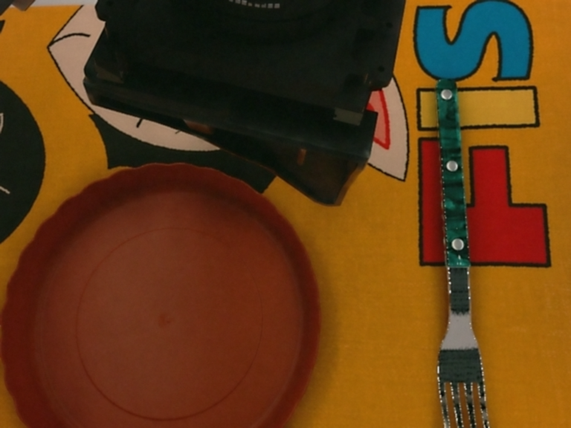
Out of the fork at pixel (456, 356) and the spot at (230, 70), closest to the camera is the spot at (230, 70).
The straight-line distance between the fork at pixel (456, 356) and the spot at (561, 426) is 0.063 meters.
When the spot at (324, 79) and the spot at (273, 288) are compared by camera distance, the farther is the spot at (273, 288).
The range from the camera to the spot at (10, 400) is 0.331 meters.
